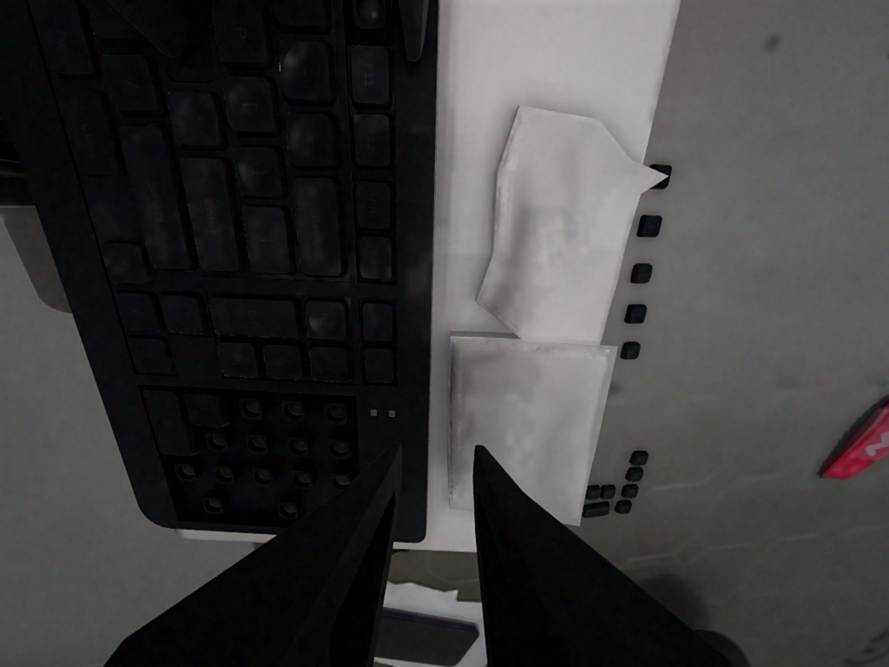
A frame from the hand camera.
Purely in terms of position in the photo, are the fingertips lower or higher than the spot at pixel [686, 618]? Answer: In the photo, the fingertips appear higher than the spot at pixel [686, 618].
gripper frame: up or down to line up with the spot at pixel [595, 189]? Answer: It's up in the gripper's frame.
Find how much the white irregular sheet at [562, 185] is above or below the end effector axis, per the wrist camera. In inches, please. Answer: Jog 3.4 in up.
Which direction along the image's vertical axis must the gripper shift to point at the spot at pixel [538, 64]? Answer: Camera frame says up.
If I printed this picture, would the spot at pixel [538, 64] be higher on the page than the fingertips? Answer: Yes.
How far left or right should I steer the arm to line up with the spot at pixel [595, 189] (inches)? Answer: Estimate: 2.2 in right.
